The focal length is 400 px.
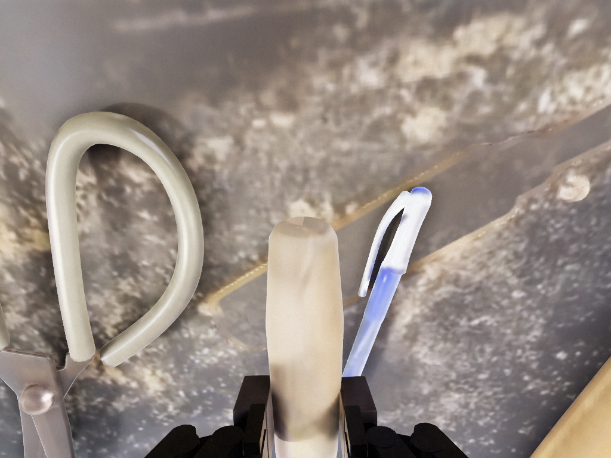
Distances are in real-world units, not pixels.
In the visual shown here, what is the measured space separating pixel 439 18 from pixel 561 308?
13.2 centimetres

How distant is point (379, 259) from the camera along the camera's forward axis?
16.1cm

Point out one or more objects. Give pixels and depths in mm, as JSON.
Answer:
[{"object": "scissors", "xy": [48, 390], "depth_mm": 172}, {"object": "wood handled awl", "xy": [296, 405], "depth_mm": 102}, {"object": "blue ballpoint pen", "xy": [364, 338], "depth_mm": 166}]

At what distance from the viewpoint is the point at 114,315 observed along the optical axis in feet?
0.589

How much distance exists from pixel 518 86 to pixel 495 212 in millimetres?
46

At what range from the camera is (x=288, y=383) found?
0.100 m

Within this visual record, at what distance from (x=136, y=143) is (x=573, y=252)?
16.8 cm

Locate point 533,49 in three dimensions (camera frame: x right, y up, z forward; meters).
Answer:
(0.067, 0.053, 0.117)

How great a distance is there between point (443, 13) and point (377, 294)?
0.098 meters

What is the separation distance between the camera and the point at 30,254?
0.164 m

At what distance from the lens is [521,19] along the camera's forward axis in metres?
0.112

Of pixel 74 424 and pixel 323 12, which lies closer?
pixel 323 12

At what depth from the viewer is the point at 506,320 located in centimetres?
17.4

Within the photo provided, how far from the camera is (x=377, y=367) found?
188mm

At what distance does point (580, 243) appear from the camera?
0.511ft

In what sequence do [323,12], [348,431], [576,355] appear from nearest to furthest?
[348,431] < [323,12] < [576,355]

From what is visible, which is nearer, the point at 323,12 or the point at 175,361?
the point at 323,12

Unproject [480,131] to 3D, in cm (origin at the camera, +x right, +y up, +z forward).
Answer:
(5.8, 3.2, 13.2)
